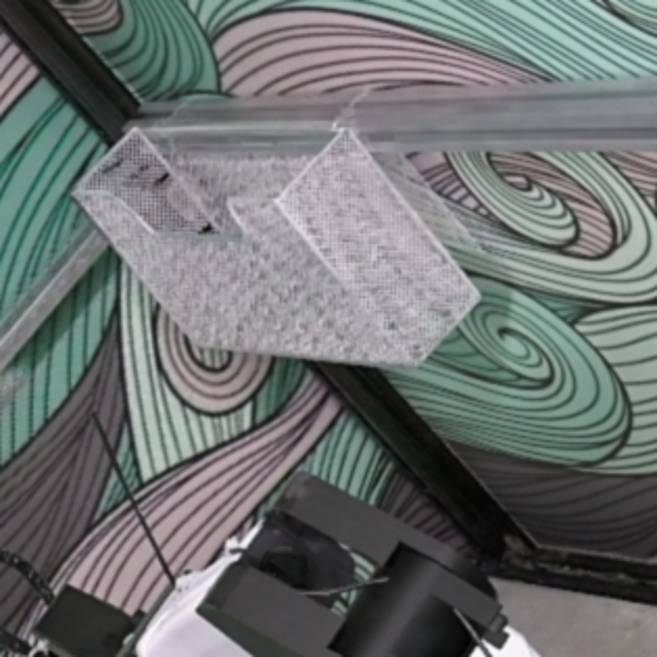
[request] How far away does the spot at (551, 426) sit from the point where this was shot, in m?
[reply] 2.19 metres
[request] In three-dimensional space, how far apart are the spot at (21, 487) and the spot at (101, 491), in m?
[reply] 0.06 metres
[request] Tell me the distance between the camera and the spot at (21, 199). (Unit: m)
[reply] 2.19 metres
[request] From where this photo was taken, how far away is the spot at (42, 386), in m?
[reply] 2.20 metres
